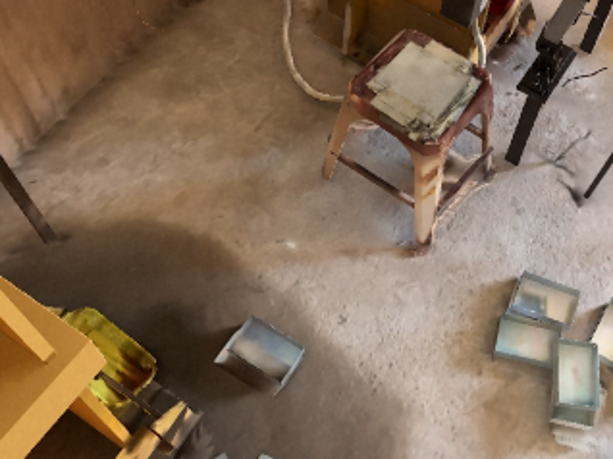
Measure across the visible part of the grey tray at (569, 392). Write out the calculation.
Physical size: about 19.8 cm
Edges: (577, 339), (577, 408)
Size in the image = 408 - 339 = 69 px
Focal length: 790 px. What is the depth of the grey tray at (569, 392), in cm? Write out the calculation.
Depth = focal length * physical size / size in the image = 790 * 19.8 / 69 = 226.7 cm
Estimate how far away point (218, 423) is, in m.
2.201
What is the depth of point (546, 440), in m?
2.259
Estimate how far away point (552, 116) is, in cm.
287.5
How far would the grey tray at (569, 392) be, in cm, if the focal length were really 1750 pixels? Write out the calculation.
Depth = focal length * physical size / size in the image = 1750 * 19.8 / 69 = 502.2 cm
